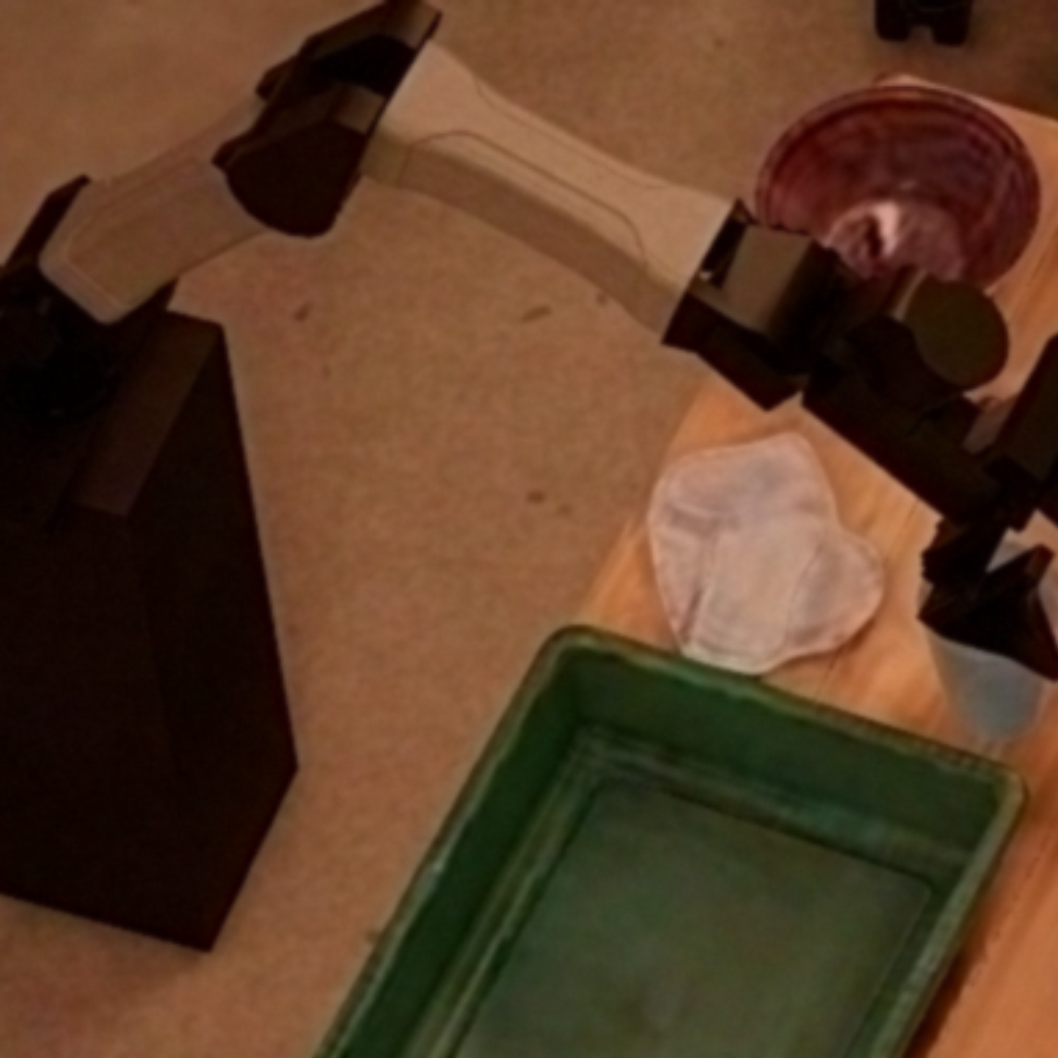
estimated 3D distance, the green tray at (731, 951) to the cloth at (790, 570)	0.25 m
the green tray at (731, 951) depth (from camera)	4.51 m
the cloth at (790, 570) depth (from camera)	4.65 m
